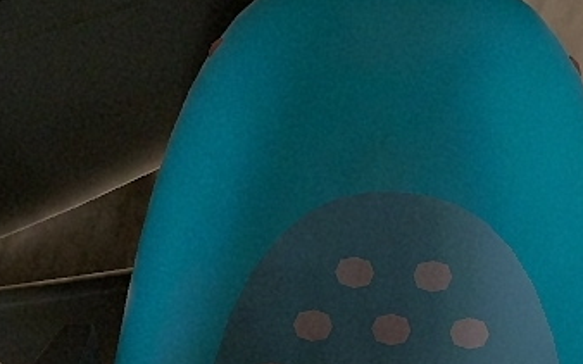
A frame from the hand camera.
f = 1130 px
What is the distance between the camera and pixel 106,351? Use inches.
8.9in.

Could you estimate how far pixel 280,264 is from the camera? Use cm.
9.8cm.

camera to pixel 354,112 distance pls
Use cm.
9.9cm.

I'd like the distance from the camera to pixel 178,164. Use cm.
10.3cm.

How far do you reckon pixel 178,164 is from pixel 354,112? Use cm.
1.7cm.

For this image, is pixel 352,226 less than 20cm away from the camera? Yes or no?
Yes.

